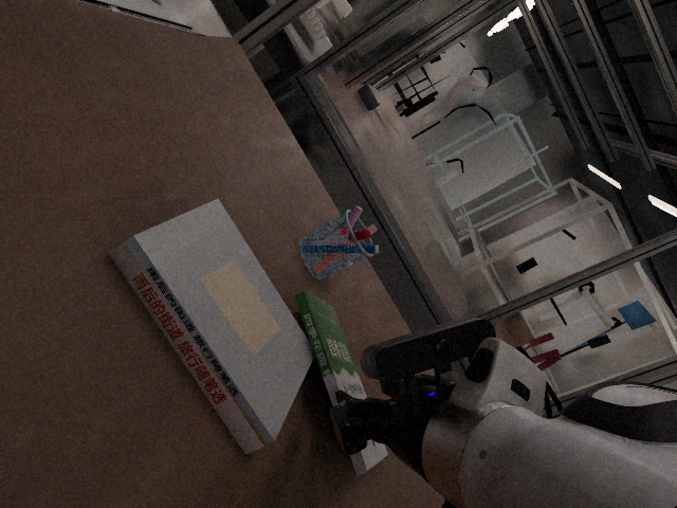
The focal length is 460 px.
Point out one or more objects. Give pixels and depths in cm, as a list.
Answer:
- mesh pen cup (311,262): 78.1 cm
- book (259,363): 48.4 cm

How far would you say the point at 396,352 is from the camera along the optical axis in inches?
14.51

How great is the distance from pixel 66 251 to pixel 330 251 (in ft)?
1.51

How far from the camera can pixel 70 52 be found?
0.51 m

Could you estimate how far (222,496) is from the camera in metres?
0.41

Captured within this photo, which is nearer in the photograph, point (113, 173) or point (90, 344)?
point (90, 344)

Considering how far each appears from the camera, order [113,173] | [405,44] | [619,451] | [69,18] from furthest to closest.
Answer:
[405,44], [69,18], [113,173], [619,451]

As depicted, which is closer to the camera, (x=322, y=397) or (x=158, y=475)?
(x=158, y=475)

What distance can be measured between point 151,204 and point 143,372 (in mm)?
195

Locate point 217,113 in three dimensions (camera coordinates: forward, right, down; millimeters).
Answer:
(762, -200, -232)

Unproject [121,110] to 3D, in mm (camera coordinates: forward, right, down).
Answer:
(537, -253, -167)

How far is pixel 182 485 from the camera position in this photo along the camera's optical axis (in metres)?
0.38

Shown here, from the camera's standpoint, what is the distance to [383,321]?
101.4 centimetres

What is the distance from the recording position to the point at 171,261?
0.44 meters

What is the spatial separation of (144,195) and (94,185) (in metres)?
0.06

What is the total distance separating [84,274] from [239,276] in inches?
6.78

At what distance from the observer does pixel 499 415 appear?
12.79 inches

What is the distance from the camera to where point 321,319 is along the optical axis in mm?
633
